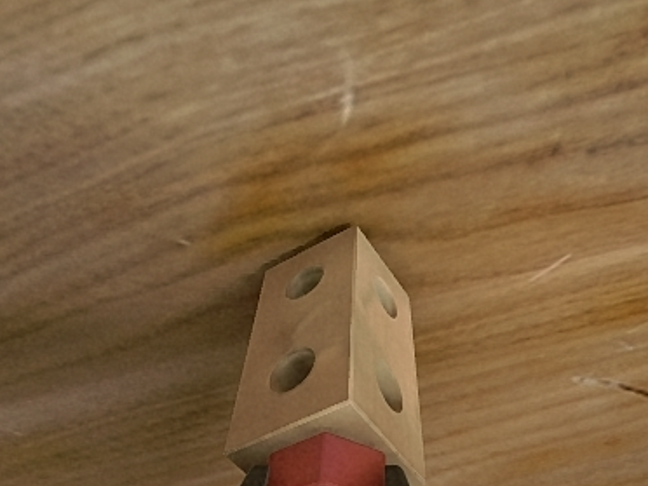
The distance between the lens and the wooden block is twelve centimetres.
